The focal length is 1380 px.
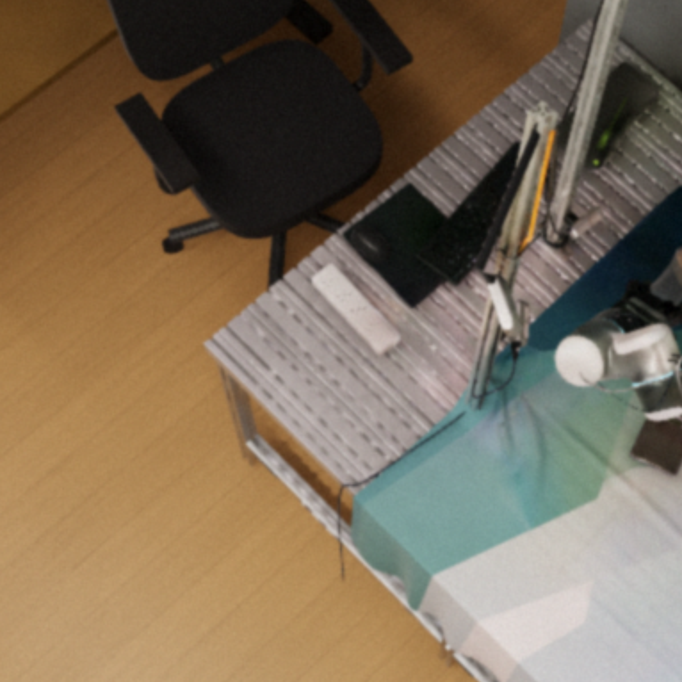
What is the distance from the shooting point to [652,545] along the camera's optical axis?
9.001 feet

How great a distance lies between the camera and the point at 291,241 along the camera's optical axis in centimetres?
388.0

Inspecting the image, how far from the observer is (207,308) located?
3.803 meters

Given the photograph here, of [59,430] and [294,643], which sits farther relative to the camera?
[59,430]

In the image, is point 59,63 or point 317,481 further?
point 317,481

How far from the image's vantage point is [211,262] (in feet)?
12.661

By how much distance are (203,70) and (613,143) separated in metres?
1.471

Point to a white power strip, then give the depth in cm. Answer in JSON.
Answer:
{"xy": [342, 296], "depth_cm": 294.9}

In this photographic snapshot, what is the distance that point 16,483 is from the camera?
361.7cm

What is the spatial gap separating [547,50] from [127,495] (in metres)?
1.787

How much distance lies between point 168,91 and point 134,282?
0.611 m

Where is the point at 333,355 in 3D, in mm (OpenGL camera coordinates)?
(-15, -31, -2940)

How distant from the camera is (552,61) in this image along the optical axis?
3208 millimetres

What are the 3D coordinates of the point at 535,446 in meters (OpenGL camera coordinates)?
(0.401, -0.217, -2.834)

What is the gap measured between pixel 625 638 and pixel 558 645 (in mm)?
135

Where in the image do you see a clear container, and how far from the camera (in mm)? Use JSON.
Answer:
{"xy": [679, 275], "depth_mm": 2791}

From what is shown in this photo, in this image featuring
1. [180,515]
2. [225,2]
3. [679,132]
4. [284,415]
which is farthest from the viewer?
[180,515]

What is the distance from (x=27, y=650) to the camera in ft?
11.292

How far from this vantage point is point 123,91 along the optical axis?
13.398 feet
